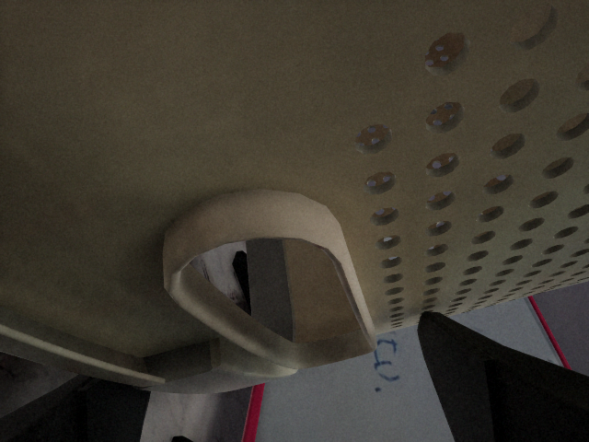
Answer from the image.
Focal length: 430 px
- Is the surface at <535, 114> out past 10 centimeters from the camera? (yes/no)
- no
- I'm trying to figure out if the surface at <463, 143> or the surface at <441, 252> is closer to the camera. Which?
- the surface at <463, 143>
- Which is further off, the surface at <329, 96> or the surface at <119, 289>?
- the surface at <119, 289>
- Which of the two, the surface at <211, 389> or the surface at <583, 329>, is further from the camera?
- the surface at <583, 329>
